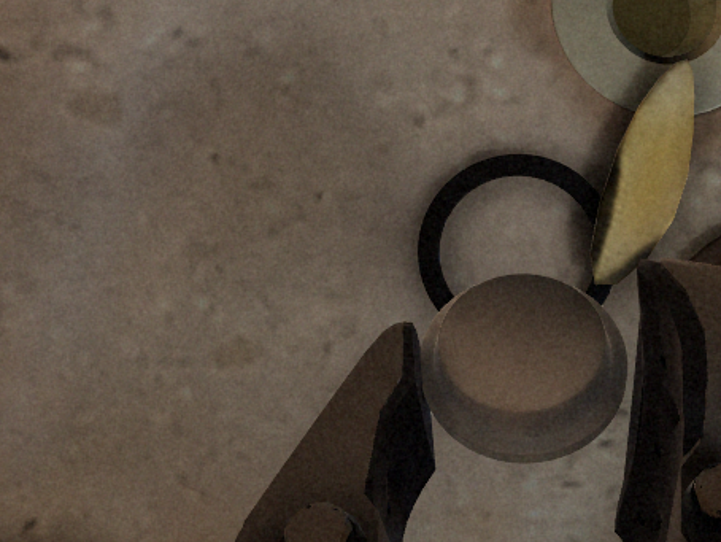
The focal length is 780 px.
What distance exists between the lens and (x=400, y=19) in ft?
0.597

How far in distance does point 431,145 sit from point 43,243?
0.103m

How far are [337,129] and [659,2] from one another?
99mm

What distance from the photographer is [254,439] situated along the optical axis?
21.1 cm

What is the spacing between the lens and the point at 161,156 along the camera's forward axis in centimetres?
19.5

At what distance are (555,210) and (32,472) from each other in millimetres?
162

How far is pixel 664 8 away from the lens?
202mm

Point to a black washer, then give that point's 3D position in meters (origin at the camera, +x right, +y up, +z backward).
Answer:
(435, 290), at (0.019, -0.005, -0.193)

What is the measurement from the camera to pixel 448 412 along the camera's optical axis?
0.120 meters

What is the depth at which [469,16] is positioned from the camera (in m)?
0.179

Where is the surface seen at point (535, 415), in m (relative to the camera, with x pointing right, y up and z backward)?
(0.026, -0.021, -0.111)

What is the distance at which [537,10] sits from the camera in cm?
17.6

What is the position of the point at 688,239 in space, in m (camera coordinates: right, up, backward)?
(0.081, 0.009, -0.181)

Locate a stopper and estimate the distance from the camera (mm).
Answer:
[483,388], 115 mm

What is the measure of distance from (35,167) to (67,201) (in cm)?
1.3

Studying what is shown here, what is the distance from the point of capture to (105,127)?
0.188m
